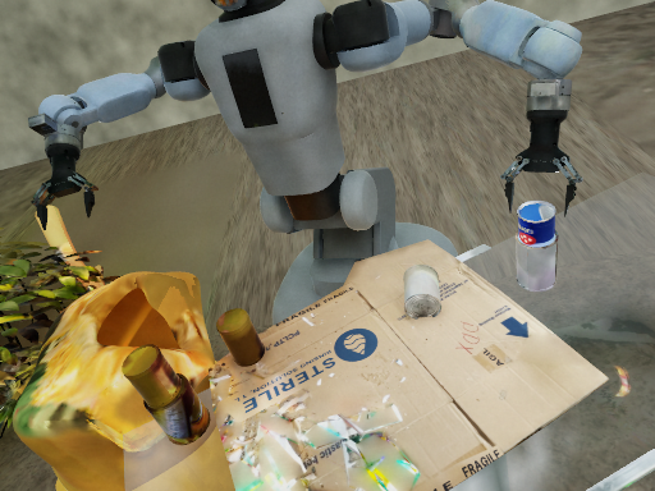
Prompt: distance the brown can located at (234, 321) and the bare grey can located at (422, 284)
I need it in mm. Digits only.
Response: 392

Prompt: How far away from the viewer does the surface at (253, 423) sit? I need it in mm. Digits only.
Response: 928

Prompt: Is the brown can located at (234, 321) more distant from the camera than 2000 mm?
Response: No.

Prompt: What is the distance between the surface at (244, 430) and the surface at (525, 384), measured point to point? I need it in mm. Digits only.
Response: 508

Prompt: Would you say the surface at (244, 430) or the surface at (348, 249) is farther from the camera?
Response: surface at (348, 249)

